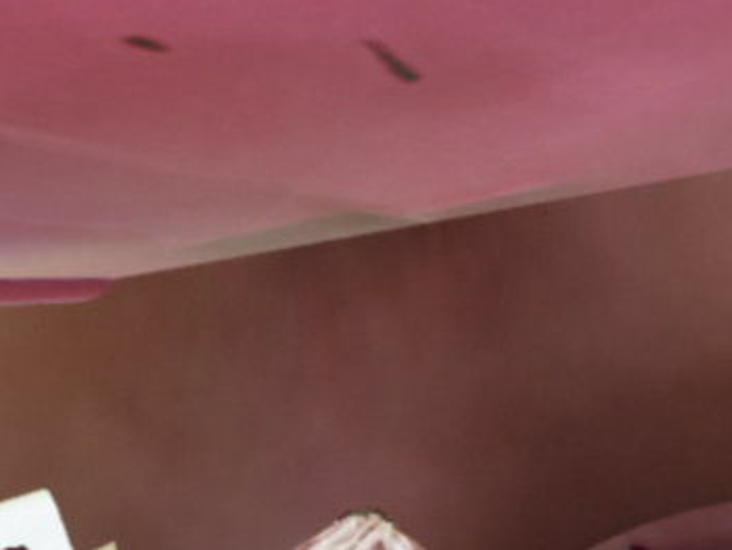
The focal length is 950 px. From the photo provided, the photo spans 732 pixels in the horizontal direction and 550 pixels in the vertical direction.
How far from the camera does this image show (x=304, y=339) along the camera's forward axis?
75.3 cm

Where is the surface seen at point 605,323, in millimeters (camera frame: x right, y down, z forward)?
(170, 34, 675)

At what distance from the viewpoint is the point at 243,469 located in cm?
76.9

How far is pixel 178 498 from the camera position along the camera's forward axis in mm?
789

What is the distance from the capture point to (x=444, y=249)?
71.5 centimetres

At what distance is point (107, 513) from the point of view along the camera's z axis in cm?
81.2

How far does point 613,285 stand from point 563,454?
0.417ft

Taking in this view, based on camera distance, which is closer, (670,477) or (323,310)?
(670,477)

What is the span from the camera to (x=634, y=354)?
2.193 ft

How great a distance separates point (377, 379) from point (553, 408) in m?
0.135

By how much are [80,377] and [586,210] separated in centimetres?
45.0

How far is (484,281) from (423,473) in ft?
0.502

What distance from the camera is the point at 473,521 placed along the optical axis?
2.314 ft

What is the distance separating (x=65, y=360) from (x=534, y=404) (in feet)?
1.339

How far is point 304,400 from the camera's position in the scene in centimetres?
75.2

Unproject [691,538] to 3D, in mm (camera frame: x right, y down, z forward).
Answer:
(172, 139, 501)

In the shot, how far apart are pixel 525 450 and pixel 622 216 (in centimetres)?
18.3

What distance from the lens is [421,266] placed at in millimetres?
721

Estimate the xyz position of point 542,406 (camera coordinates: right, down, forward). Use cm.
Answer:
(12.8, 9.6, 68.9)
